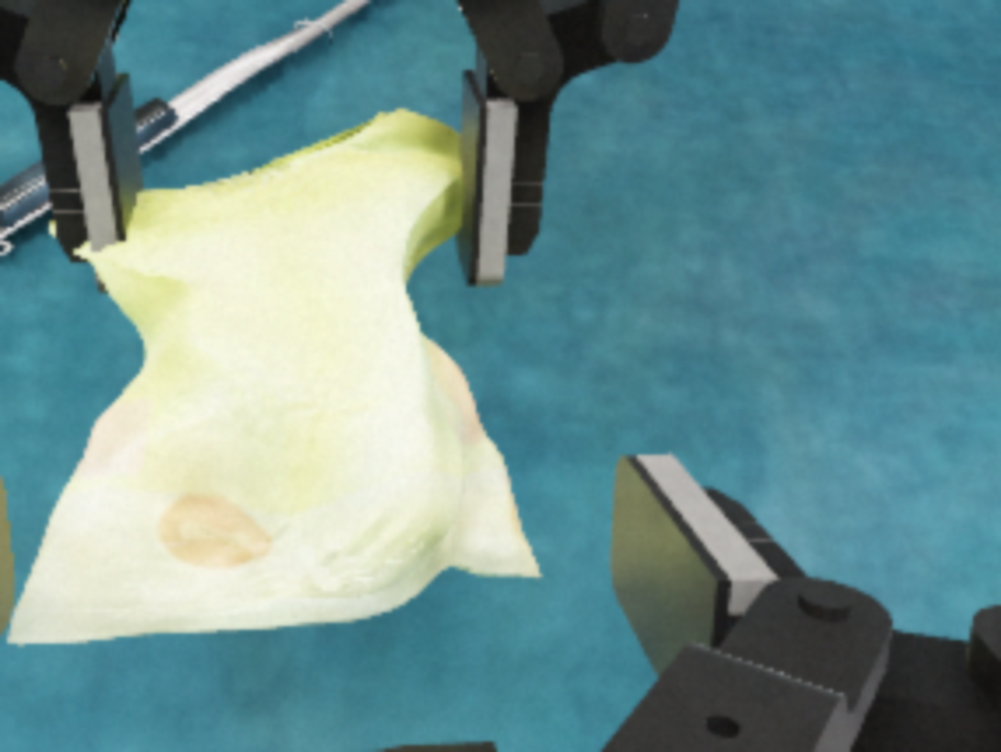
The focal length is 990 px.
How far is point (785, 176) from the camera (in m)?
0.346
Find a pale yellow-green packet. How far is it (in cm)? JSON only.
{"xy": [271, 442], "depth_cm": 15.5}
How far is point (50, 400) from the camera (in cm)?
29.0
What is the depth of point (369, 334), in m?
0.161
